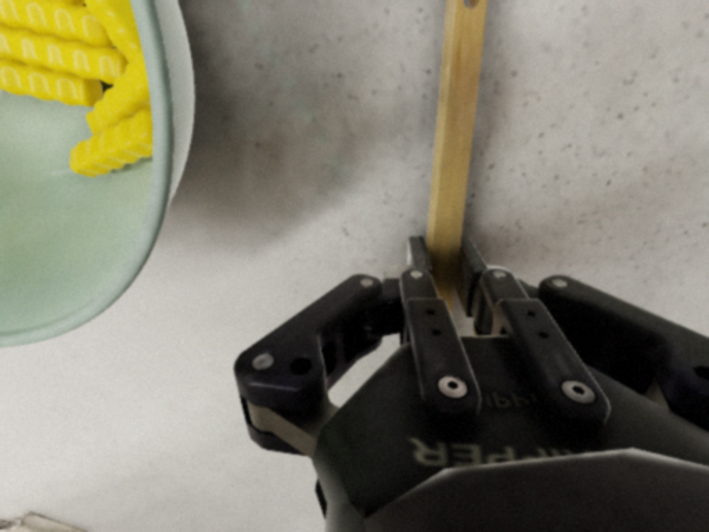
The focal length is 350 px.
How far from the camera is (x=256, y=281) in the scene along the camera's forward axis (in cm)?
19.7

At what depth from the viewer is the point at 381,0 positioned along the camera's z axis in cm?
13.3

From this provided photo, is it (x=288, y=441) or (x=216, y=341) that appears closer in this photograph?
(x=288, y=441)

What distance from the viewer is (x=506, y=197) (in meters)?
0.167

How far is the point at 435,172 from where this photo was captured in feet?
0.453

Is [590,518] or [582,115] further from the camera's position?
[582,115]

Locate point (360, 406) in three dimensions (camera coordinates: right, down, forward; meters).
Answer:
(0.001, 0.032, 0.079)

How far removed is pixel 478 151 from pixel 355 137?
5.6 centimetres

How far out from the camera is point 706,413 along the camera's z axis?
0.079 meters

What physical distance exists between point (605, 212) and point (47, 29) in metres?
0.242

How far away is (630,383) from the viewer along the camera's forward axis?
104mm

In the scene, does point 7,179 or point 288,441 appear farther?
point 7,179

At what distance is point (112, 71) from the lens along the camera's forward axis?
13.1cm

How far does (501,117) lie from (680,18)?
2.68 inches

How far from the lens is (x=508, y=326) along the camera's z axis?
96mm

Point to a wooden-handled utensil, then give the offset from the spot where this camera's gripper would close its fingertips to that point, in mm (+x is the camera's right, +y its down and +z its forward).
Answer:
(456, 169), offset (0, -32, -34)

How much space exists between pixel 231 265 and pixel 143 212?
6.3 centimetres

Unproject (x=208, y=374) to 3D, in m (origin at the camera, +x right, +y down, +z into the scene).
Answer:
(-0.097, 0.072, 0.234)
